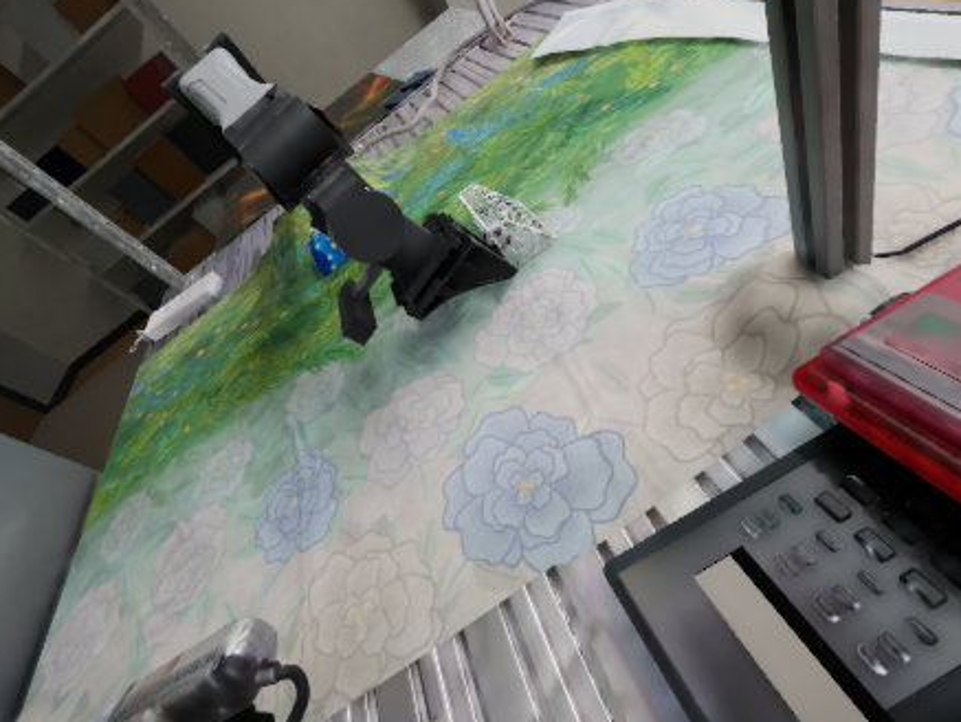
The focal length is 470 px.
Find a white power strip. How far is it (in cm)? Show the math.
Pixel: (203, 293)
Edge pixels: (145, 335), (221, 279)
Size in pixels = sqrt((221 - 145)^2 + (335 - 279)^2) = 94 px
Real size ≈ 19.9 cm
Depth = focal length * real size / size in pixels = 470 * 19.9 / 94 = 99.5 cm
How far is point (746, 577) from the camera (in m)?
0.227
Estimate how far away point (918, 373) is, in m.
0.210
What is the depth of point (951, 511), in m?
0.216
